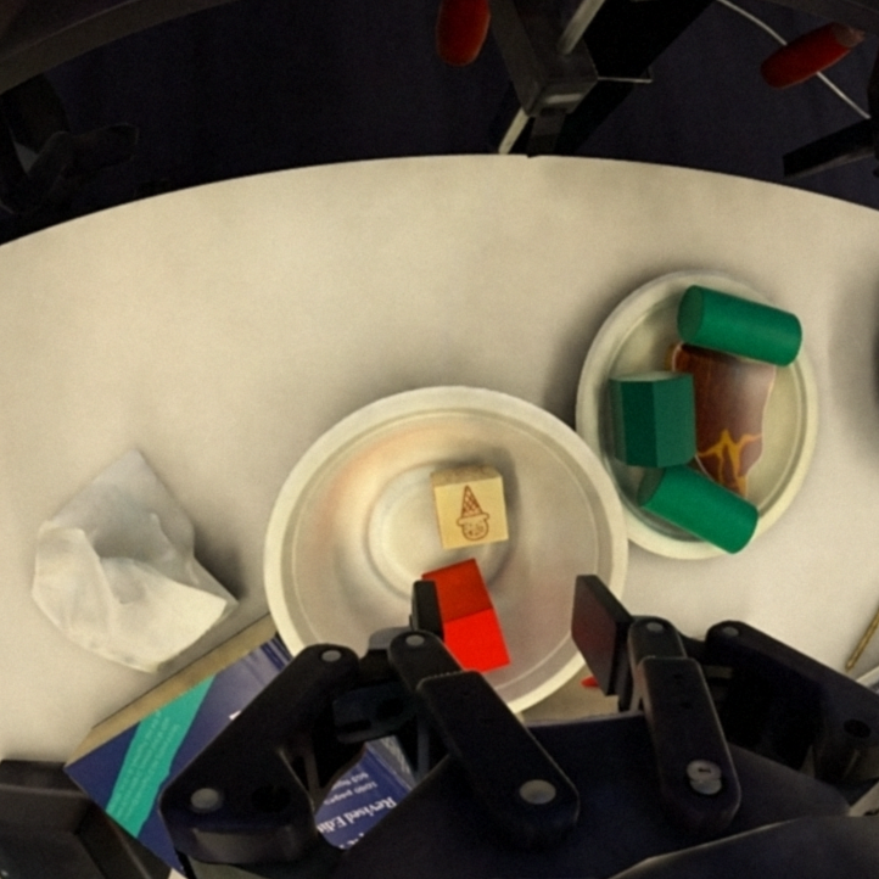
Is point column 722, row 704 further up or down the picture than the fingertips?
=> down
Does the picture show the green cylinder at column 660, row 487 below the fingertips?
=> no
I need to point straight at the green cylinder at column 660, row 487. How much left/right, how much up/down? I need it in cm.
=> 9.1 centimetres right / 1.7 centimetres up
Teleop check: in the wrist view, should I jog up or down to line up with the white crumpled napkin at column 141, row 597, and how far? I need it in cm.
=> 2.5 centimetres down
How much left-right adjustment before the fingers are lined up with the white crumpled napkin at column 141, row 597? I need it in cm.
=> 14.9 centimetres left
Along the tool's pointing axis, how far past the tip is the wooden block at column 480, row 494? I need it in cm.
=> 7.8 centimetres
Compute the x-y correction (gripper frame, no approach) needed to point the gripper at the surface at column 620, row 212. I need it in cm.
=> 7.8 centimetres right / 15.3 centimetres up
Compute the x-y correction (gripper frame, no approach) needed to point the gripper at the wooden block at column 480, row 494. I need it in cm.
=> 0.2 centimetres right / 1.5 centimetres up
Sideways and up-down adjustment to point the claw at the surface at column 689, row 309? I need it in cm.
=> 10.6 centimetres right / 10.3 centimetres up
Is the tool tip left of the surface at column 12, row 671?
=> no
